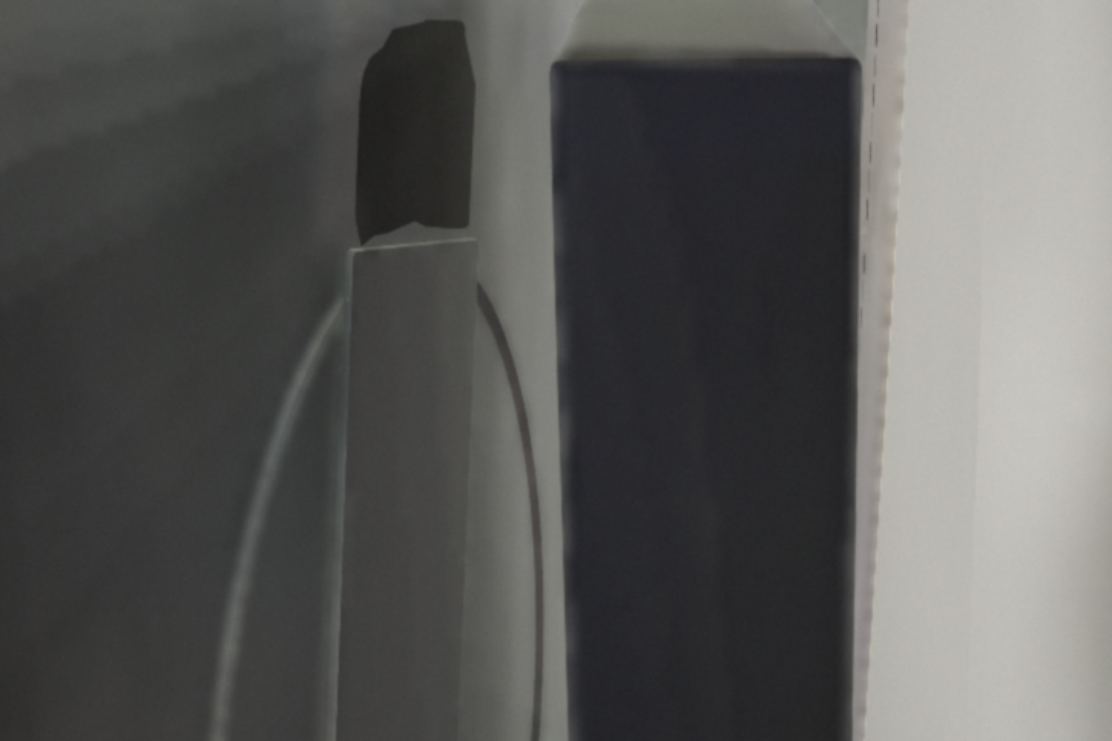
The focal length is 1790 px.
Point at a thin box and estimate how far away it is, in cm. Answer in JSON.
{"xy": [744, 269], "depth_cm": 11.6}
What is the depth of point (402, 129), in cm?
19.6
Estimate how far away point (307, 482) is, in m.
0.19
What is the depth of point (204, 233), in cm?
17.0
